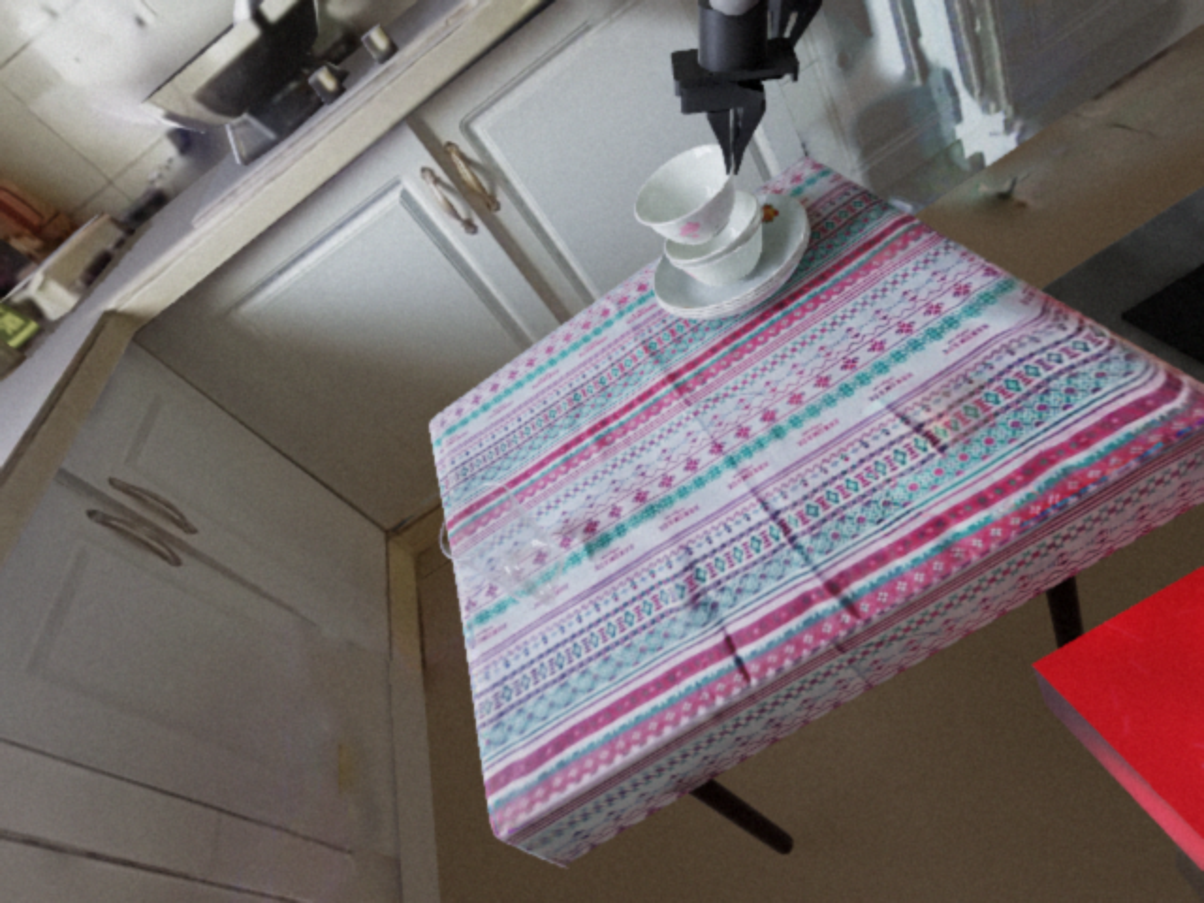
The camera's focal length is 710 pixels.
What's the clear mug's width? 67 mm
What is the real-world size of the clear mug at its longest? 116 mm
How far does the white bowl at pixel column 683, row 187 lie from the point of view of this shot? 728 mm
